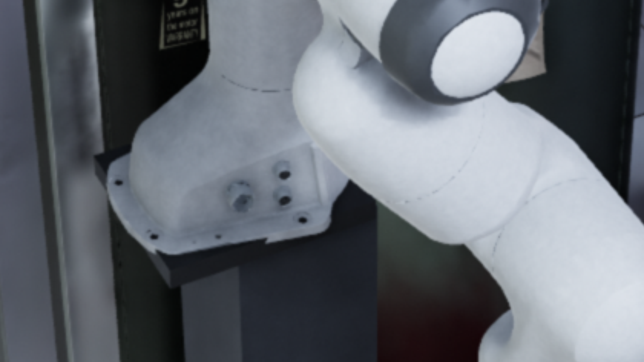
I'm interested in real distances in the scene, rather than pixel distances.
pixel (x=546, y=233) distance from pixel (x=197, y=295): 0.78 m
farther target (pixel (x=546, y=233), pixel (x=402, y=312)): Pixel (x=402, y=312)
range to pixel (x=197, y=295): 2.96 m
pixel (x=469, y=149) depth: 2.12 m
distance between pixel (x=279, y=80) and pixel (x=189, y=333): 0.40 m
